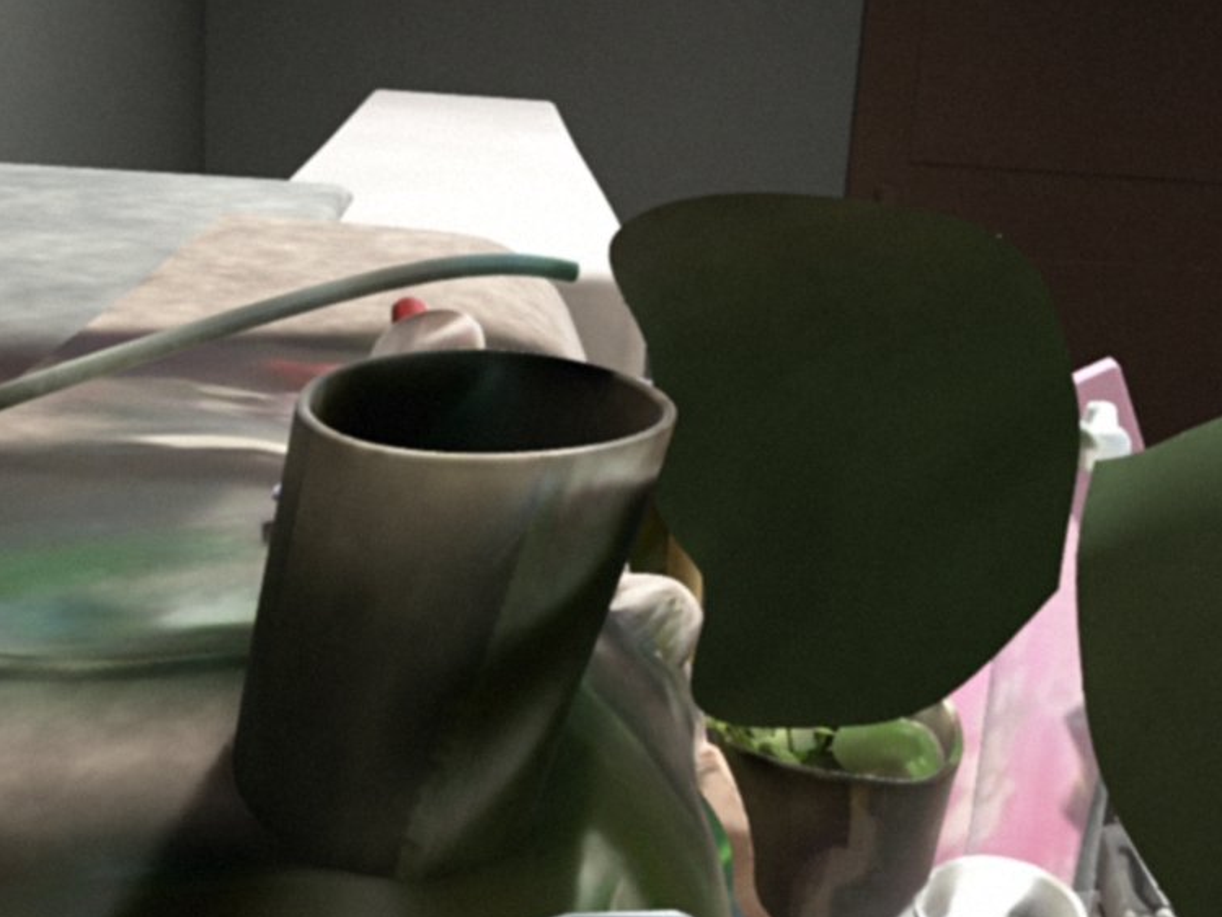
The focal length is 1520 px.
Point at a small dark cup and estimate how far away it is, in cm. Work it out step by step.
Location: (535, 509)
Opposite edges: (262, 576), (596, 643)
Span in the image = sqrt((596 - 262)^2 + (643 - 576)^2) = 341 px
Physical span ≈ 4.4 cm
Distance = focal length * physical span / span in the image = 1520 * 4.4 / 341 = 19.6 cm
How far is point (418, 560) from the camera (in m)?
0.185
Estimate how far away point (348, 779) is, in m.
0.189
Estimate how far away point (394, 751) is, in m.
0.188
